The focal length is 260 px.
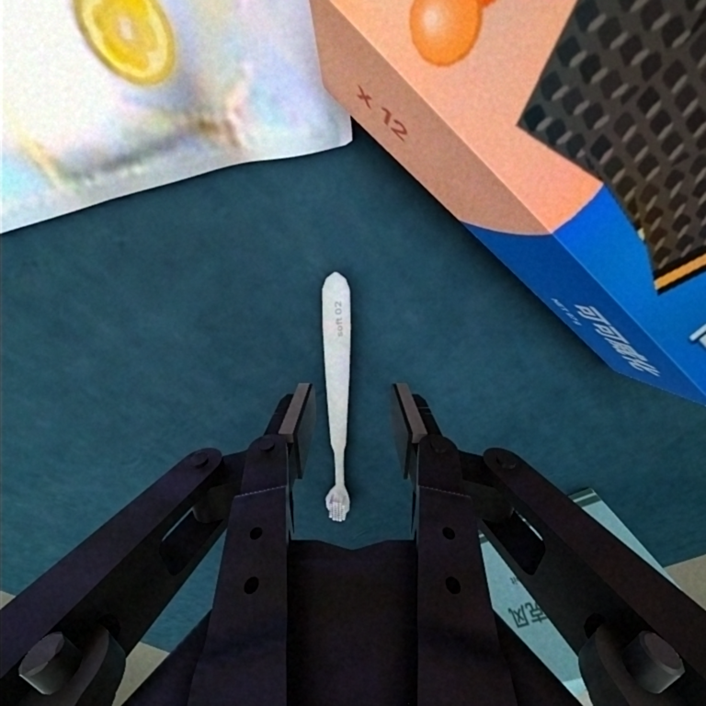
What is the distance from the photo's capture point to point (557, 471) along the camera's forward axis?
0.201 m

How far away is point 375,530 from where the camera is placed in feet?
0.762

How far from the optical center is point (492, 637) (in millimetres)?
39

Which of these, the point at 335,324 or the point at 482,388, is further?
the point at 482,388

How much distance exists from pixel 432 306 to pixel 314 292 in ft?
0.218

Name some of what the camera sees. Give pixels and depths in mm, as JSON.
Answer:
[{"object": "white toothbrush", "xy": [338, 412], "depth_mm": 165}]

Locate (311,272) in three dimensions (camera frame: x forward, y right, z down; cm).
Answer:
(13.7, -2.2, -4.3)

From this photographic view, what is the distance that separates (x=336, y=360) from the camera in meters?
0.150

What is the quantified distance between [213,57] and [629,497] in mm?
380

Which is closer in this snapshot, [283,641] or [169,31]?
[283,641]

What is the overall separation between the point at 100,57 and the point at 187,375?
141 millimetres

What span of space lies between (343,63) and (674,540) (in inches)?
16.96

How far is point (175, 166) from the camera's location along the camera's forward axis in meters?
0.113

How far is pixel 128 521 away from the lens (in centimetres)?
6.0

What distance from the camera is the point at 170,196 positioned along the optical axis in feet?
0.401

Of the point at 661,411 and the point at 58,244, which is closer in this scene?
the point at 58,244

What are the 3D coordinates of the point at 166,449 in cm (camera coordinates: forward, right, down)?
(19.0, -13.8, 7.2)

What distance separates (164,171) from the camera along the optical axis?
11.4 cm
